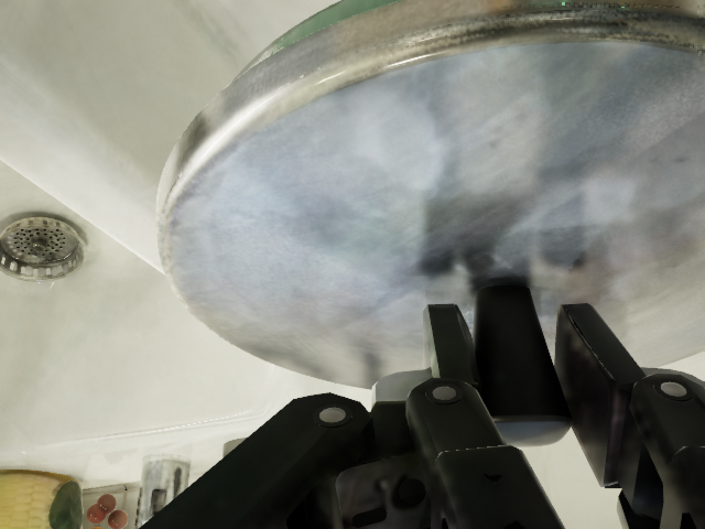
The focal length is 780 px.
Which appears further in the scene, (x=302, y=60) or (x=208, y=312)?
(x=208, y=312)

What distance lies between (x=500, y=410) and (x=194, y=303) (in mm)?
76

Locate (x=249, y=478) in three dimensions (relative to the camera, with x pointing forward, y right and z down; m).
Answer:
(0.104, -0.014, 0.029)

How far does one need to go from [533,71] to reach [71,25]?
1.073 ft

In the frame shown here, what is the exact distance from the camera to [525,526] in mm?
86

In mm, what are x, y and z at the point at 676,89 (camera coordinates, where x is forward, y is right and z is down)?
(121, 51, -27)

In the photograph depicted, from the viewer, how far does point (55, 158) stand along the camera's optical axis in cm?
38.2

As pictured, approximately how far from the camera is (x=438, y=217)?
0.147m

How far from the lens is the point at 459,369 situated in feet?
0.454

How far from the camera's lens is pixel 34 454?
741 millimetres

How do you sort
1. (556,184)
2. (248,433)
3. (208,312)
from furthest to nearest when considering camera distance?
(248,433)
(208,312)
(556,184)

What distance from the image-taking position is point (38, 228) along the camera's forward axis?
2.425ft

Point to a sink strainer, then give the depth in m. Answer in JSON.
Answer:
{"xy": [49, 245], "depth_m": 0.763}

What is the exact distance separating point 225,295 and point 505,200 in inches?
2.76

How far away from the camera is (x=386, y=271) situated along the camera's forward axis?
163 millimetres

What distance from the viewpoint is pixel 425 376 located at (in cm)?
14.1

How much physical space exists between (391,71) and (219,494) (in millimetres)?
66

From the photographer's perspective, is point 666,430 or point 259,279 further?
point 259,279
